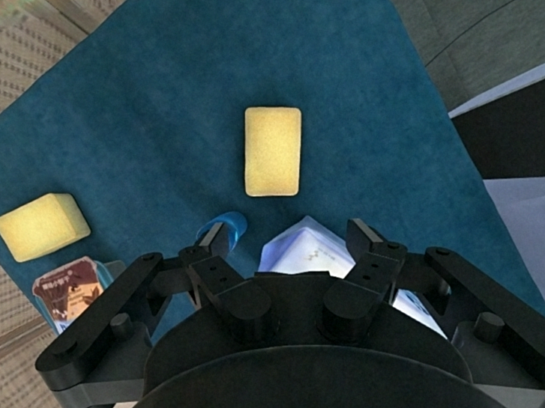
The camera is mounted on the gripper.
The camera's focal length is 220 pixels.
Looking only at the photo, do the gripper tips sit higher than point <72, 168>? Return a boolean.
False.
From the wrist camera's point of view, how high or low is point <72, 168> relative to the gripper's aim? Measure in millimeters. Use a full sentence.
To line the gripper up with point <72, 168> in its own frame, it must move 18 mm up.
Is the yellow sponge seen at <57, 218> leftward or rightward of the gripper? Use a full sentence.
To grasp the yellow sponge seen at <57, 218>, the jaws have to slide left.
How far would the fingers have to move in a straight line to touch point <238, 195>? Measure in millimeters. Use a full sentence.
The straight-line distance between the gripper tips and point <238, 195> is 181 mm.
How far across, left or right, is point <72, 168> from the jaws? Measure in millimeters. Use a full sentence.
With respect to the gripper tips, the lateral displacement of point <72, 168> is 319 mm left.
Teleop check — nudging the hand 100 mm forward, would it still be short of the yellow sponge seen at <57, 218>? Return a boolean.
true
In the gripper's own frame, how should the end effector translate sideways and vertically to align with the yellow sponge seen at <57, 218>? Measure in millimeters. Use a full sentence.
The alignment correction needed for the yellow sponge seen at <57, 218> in gripper coordinates is 321 mm left and 46 mm down.
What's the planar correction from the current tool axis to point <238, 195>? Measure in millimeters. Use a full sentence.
In the tool frame, pointing the fingers straight at point <238, 195> calls for a shift of 64 mm left and 16 mm down.
